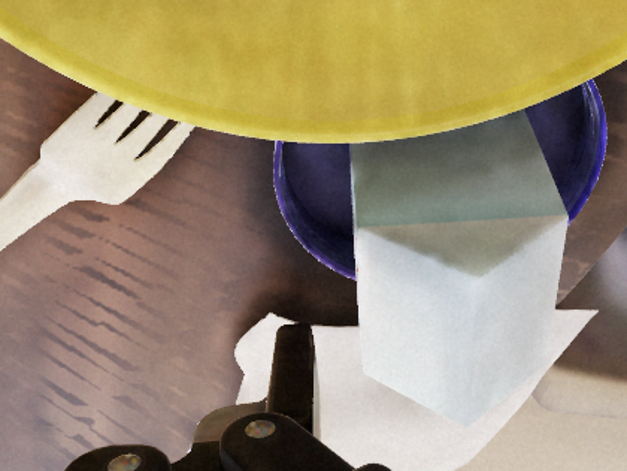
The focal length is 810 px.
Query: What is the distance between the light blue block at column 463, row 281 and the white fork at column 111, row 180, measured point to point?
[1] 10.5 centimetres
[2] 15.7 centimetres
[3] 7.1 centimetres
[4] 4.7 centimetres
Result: 1
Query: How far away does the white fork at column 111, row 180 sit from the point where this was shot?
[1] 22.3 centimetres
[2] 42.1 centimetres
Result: 1
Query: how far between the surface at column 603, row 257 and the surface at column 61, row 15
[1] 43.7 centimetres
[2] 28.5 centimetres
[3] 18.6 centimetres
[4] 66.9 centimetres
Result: 4
